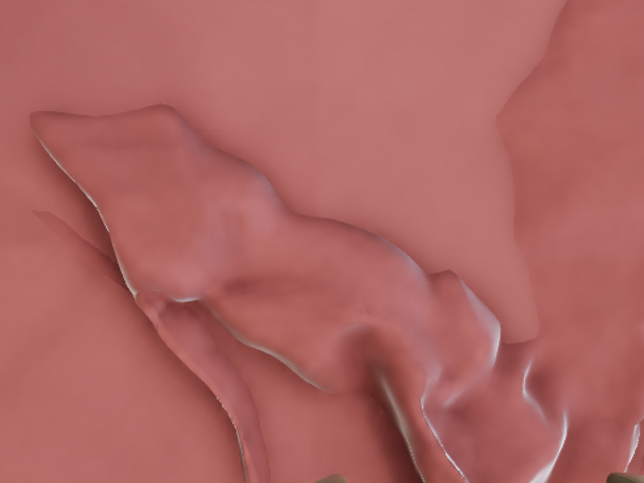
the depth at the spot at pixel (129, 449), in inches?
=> 10.5 inches.
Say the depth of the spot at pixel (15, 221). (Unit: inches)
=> 10.3 inches.
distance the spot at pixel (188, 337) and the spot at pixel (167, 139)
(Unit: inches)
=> 2.4 inches.
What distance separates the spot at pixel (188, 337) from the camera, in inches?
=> 10.2 inches.
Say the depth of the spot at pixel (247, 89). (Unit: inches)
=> 10.1 inches.
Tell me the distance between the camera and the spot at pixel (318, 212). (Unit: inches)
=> 10.2 inches.
